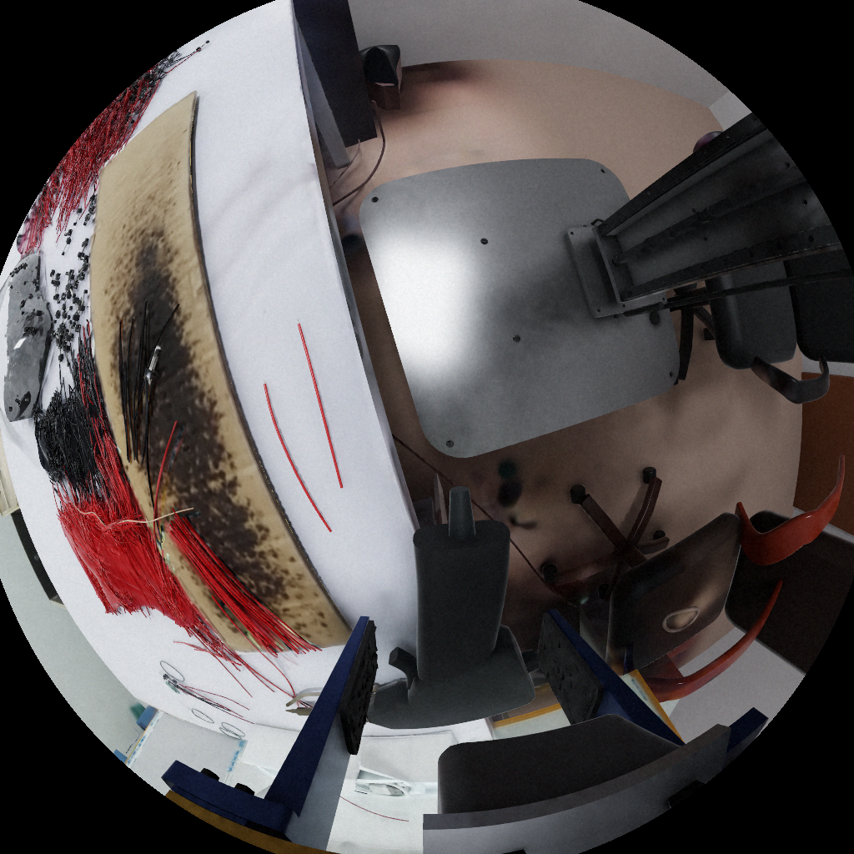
How far are the fingers' ends from the spot at pixel [270, 518] in centimeters?
Answer: ~10.3 centimetres
The spot at pixel [184, 356]: left or right of the hand?
Answer: left
Along the gripper's pointing direction, how far is the fingertip plane from the dark grey soldering gun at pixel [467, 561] in centimeters?
Answer: ~1.2 centimetres
How far do I shift left or right to line up with the dark grey soldering gun in centimeters?
Answer: right by 0.3 centimetres
Robot, how far forward along the gripper's axis is the spot at pixel [184, 356] from your fingertips in centimeters?
Answer: ~0.8 centimetres
